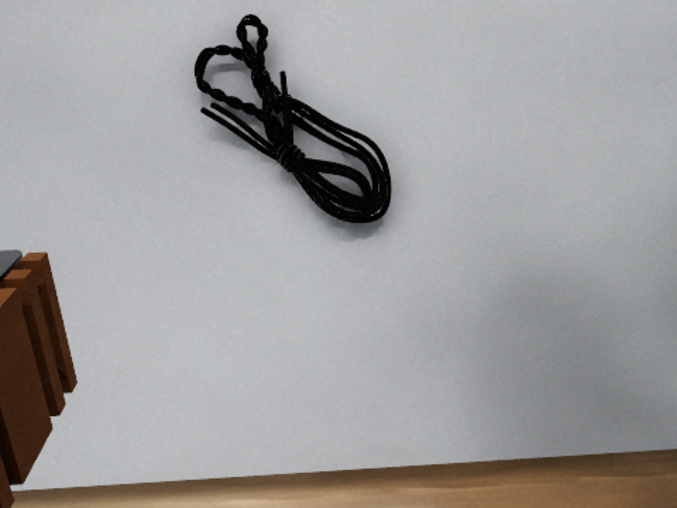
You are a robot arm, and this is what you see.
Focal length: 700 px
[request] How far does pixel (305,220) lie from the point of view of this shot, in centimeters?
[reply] 19.3 centimeters
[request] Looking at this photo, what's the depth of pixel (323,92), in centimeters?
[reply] 20.3 centimeters
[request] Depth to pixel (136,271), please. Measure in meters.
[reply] 0.189 meters
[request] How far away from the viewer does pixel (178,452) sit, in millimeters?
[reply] 177 millimeters
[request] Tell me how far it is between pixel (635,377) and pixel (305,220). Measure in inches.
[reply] 3.8 inches
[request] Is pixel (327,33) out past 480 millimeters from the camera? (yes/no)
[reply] No
